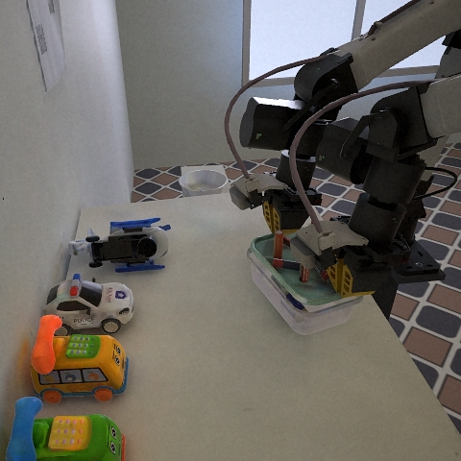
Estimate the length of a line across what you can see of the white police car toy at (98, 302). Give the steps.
Physical span ≈ 13.7 cm
Endpoints: (43, 306), (133, 301)
Apparent span = √((133 - 43)² + (306 - 301)²) = 90 px
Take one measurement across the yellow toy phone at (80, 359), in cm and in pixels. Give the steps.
Physical span ≈ 13.3 cm
Endpoints: (31, 359), (128, 359)
Apparent span = 128 - 31 = 97 px
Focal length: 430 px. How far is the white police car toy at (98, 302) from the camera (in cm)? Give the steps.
Depth = focal length · physical span / apparent span = 430 · 13.7 / 90 = 65.5 cm
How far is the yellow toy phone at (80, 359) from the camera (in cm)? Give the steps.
Depth = focal length · physical span / apparent span = 430 · 13.3 / 97 = 59.0 cm
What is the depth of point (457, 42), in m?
0.64
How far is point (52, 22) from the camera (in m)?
0.83
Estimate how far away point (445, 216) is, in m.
2.25
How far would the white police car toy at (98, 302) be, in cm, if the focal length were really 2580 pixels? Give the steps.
Depth = focal length · physical span / apparent span = 2580 · 13.7 / 90 = 392.7 cm
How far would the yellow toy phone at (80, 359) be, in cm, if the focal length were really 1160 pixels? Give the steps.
Depth = focal length · physical span / apparent span = 1160 · 13.3 / 97 = 159.1 cm
